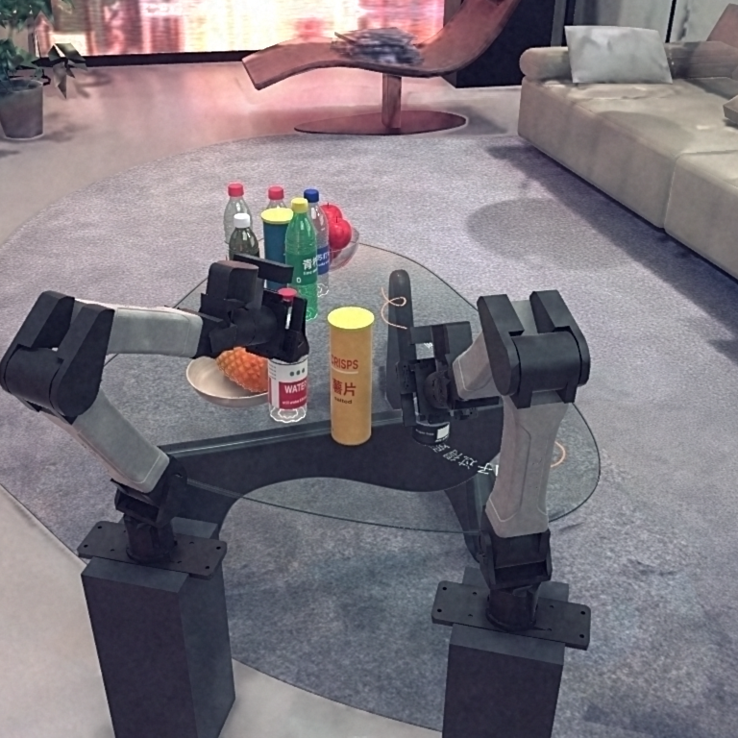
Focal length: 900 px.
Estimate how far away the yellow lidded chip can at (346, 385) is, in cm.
142.7
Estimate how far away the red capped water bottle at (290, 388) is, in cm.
145.4
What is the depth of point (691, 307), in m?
2.738
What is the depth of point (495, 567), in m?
1.092
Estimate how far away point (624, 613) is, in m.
1.655
